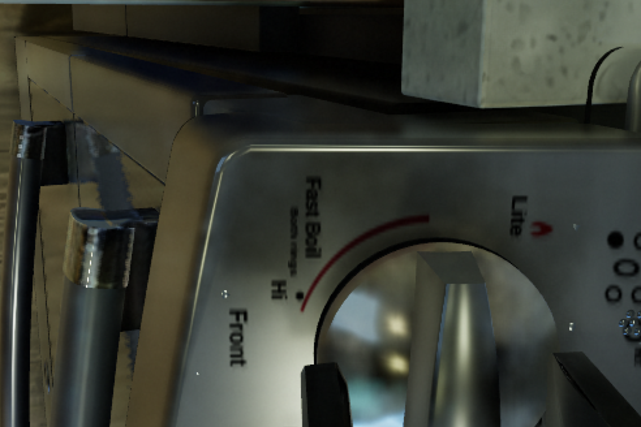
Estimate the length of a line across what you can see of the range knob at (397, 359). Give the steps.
True span ≈ 5.2 cm
Opposite edges: (319, 321), (534, 426)
Apparent span = √((534 − 319)² + (426 − 321)²) = 239 px
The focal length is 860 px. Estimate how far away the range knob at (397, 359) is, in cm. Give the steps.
Distance = focal length × true span / apparent span = 860 × 5.2 / 239 = 18.7 cm
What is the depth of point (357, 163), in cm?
18.6
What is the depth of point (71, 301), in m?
0.32
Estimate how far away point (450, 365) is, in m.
0.16
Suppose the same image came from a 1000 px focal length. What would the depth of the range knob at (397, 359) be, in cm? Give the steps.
Distance = focal length × true span / apparent span = 1000 × 5.2 / 239 = 21.8 cm
